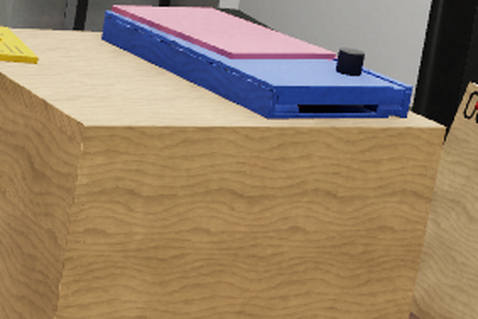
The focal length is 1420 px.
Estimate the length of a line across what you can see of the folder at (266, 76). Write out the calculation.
True size: about 16.7 cm
Opposite edges: (137, 57), (410, 99)
Size in the image = sqrt((410 - 137)^2 + (99 - 57)^2) = 276 px
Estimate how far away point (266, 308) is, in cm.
78.5
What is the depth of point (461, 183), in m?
1.101
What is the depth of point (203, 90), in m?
0.820
